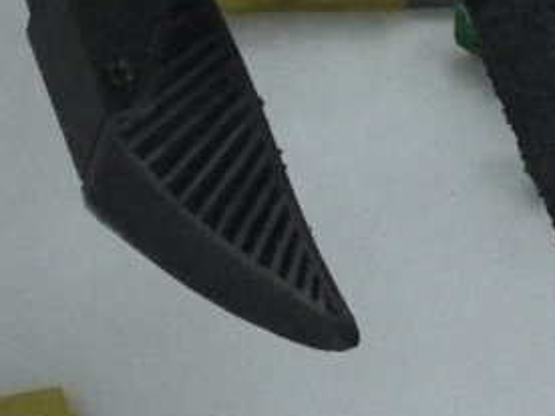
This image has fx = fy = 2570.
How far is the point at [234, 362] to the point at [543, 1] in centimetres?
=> 15.5
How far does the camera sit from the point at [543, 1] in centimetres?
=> 44.8
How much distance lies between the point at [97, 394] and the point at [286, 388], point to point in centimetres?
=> 4.2
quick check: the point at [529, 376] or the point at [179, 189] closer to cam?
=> point at [179, 189]
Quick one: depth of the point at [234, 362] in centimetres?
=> 57.5
